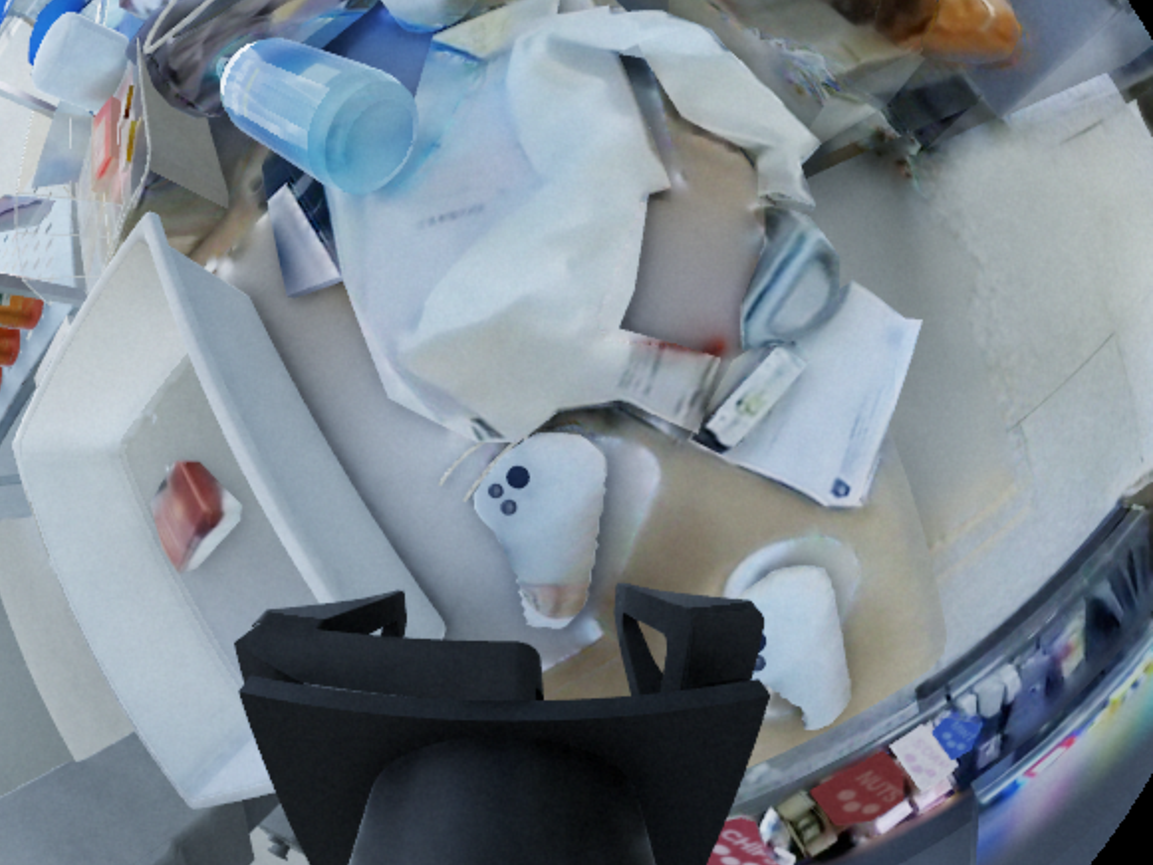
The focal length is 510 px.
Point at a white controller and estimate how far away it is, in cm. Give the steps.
Position in the image: (546, 477)
Edges: (521, 602), (540, 432)
Size in pixels = √((540 - 521)² + (602 - 432)²) = 171 px
Actual size ≈ 10.4 cm
Distance from the camera = focal length × actual size / size in pixels = 510 × 10.4 / 171 = 31.0 cm
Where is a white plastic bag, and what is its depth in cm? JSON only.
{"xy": [495, 350], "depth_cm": 29.7}
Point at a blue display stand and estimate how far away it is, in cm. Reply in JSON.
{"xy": [116, 22], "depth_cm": 43.3}
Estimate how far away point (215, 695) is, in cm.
33.7
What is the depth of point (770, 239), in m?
0.275
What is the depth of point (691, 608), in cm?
10.9
